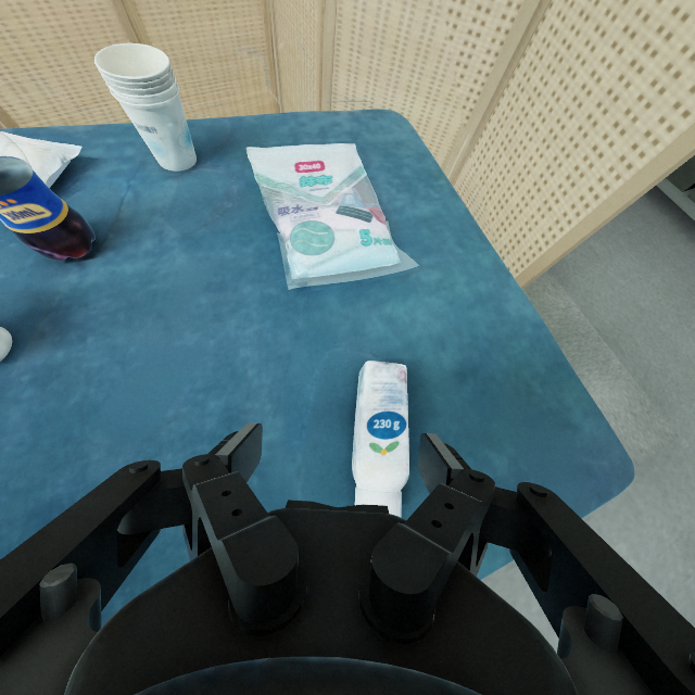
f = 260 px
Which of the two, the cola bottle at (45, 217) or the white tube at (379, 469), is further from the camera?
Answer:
The cola bottle
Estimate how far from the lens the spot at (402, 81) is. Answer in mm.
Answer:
773 mm
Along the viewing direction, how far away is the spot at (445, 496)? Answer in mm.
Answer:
76 mm
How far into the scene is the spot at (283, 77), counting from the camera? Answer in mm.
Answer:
1110 mm
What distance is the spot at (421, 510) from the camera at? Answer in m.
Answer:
0.070 m
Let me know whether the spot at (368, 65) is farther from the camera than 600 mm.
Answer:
Yes
